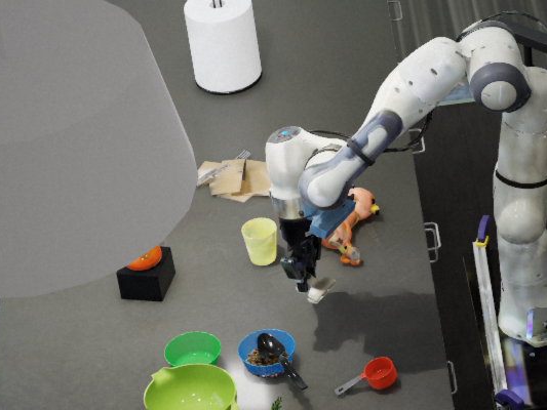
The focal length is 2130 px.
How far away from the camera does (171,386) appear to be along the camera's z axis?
4.334m

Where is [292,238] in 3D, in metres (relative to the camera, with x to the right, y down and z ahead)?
(0.040, 0.068, 4.337)

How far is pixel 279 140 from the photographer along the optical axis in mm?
4253

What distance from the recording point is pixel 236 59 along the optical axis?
5.231 meters

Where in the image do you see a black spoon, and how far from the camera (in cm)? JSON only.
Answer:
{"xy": [272, 345], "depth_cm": 443.5}

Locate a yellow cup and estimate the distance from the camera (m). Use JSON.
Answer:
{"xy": [265, 242], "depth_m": 4.658}

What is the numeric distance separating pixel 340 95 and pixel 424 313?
885mm

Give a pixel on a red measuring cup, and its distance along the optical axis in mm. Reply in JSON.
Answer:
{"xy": [375, 372], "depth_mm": 4358}

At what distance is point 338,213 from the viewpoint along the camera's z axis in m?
4.315

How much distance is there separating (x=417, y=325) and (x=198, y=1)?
1.185m

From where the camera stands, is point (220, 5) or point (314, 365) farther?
point (220, 5)

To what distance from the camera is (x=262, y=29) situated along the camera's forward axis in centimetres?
552.0

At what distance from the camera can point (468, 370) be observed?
573.0 cm

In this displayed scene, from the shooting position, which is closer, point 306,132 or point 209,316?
point 306,132

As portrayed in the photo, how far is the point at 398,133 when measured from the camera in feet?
13.553

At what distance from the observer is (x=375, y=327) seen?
4.488m

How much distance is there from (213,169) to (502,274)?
0.866 metres

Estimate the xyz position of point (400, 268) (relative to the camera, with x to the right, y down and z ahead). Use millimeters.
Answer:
(277, 137, 4641)

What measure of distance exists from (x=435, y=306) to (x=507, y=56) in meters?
0.676

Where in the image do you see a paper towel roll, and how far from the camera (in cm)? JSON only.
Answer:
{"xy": [229, 27], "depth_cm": 517.4}

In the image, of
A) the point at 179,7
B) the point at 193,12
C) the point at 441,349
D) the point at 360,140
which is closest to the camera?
the point at 360,140
